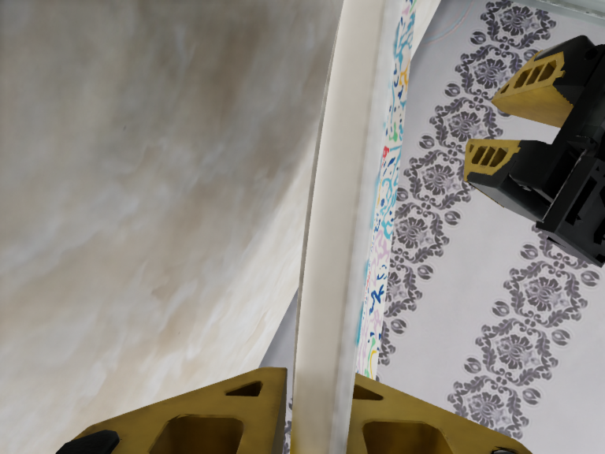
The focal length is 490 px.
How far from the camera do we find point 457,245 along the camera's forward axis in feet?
1.563

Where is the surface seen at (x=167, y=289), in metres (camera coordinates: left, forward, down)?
(0.069, 0.247, 0.032)

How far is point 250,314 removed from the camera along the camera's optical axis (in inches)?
14.87

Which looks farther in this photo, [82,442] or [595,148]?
[595,148]

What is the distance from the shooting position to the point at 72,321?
192 mm

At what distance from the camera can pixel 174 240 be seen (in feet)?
0.763

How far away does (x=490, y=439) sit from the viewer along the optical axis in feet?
0.213

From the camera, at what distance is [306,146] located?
1.083ft

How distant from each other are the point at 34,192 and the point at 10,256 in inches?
0.86

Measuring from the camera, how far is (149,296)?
0.770 feet

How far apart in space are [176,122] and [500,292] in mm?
371

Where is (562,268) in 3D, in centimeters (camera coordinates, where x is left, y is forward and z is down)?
(-24.1, 45.0, 3.8)

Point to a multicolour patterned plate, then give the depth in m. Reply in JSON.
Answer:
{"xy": [348, 136], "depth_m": 0.054}

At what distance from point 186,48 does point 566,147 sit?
16.0 centimetres

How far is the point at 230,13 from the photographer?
7.69 inches

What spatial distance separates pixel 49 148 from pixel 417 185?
15.65 inches

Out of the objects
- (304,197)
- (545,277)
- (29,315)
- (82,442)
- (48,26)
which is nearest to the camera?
(82,442)

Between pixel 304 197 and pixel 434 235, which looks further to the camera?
pixel 434 235
